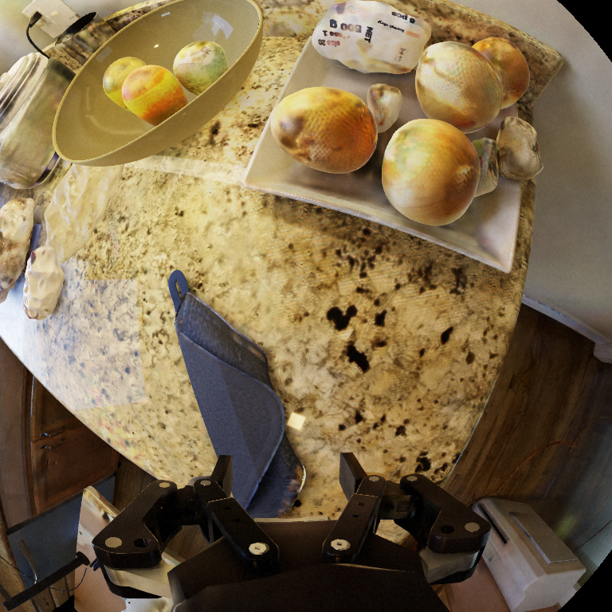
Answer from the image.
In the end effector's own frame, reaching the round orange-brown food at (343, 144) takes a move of 5 cm right, 23 cm up and 1 cm forward.
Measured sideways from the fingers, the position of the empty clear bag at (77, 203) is 26 cm left.
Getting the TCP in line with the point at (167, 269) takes 12 cm left and 16 cm up.
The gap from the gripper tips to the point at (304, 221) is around 21 cm.
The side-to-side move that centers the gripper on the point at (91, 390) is 25 cm left.
